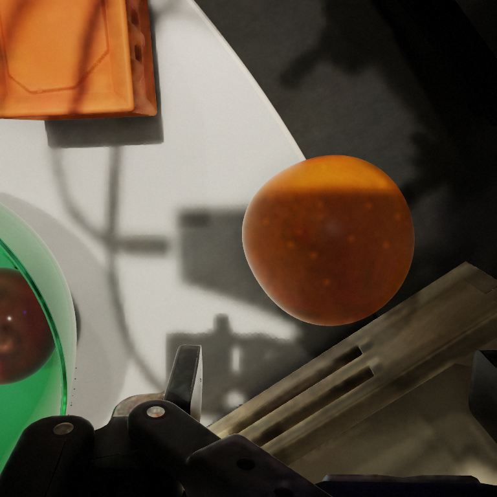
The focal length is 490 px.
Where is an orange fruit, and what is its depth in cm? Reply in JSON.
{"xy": [331, 239], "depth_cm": 17.3}
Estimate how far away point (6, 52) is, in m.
0.176
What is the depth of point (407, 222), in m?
0.188
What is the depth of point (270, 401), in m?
0.249
